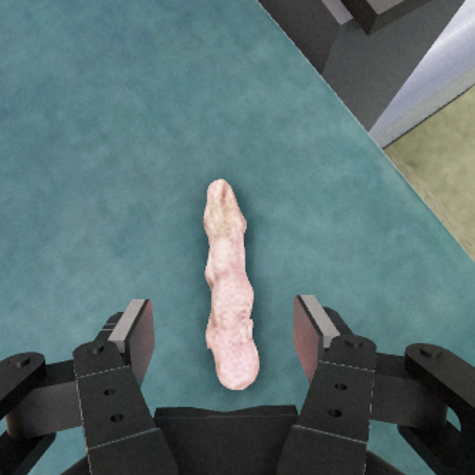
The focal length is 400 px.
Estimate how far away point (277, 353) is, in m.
0.208
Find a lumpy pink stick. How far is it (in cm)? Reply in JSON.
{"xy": [224, 251], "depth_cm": 19.8}
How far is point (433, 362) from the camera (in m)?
0.100
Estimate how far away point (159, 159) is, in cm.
22.9
